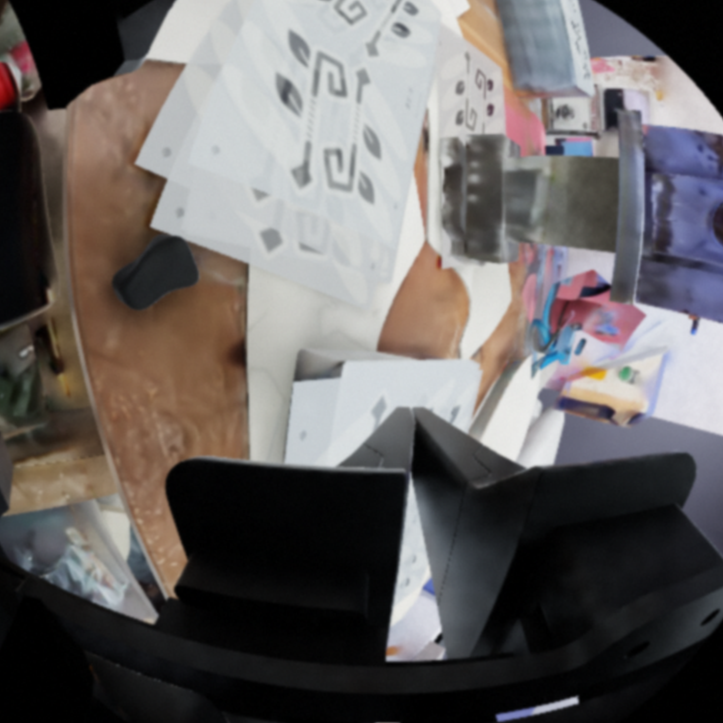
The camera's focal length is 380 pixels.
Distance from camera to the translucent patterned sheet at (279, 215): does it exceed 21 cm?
Nope
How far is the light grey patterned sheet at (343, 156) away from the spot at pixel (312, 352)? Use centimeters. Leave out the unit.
10.3
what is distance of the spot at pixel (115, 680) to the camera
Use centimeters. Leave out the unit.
1.3
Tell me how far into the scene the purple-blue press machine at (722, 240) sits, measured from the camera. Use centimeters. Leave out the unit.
14.7
